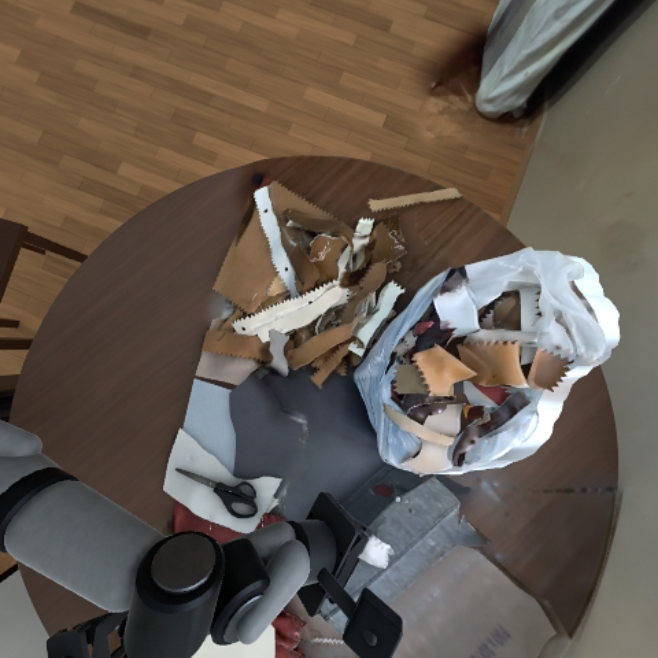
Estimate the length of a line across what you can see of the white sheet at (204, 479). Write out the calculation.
Physical span ≈ 19.3 cm
Endpoints: (168, 461), (269, 512)
Span in the image = sqrt((269 - 168)^2 + (512 - 461)^2) = 113 px
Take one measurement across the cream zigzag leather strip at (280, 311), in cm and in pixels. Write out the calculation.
Physical span ≈ 16.8 cm
Endpoints: (236, 331), (323, 293)
Span in the image = sqrt((323 - 236)^2 + (331 - 293)^2) = 95 px
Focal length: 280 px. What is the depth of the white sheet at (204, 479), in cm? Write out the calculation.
Distance from the camera = focal length * physical span / span in the image = 280 * 19.3 / 113 = 47.8 cm
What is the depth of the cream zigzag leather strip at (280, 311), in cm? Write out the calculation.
Distance from the camera = focal length * physical span / span in the image = 280 * 16.8 / 95 = 49.5 cm
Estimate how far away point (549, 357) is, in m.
0.35
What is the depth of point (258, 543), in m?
0.28
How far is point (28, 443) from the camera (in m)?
0.28
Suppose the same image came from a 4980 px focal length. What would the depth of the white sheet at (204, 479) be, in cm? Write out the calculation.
Distance from the camera = focal length * physical span / span in the image = 4980 * 19.3 / 113 = 850.6 cm
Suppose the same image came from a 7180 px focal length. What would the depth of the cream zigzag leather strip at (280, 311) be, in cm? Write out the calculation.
Distance from the camera = focal length * physical span / span in the image = 7180 * 16.8 / 95 = 1269.7 cm
